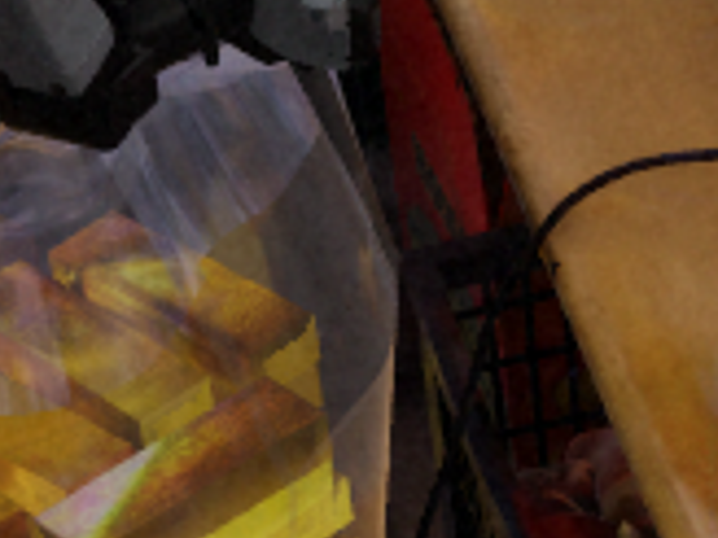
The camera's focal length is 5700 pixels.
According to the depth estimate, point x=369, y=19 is 3.4 metres from the camera.
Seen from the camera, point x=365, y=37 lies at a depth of 3.4 metres.
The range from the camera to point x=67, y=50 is 3.3 metres.
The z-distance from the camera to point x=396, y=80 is 4.0 metres.
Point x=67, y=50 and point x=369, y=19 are 0.2 metres apart.
